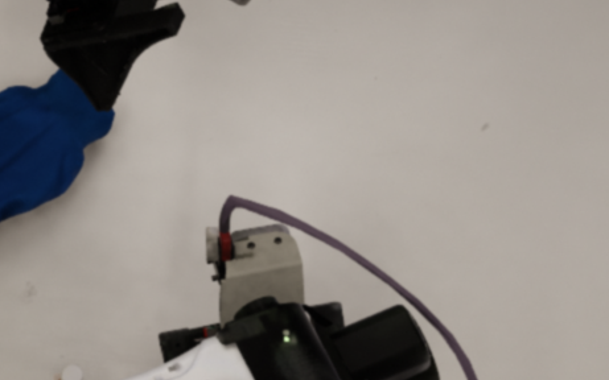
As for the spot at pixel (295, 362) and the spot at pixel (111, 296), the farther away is the spot at pixel (111, 296).
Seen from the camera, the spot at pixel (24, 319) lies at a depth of 8.4 feet.
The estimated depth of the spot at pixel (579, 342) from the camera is 8.5 feet.
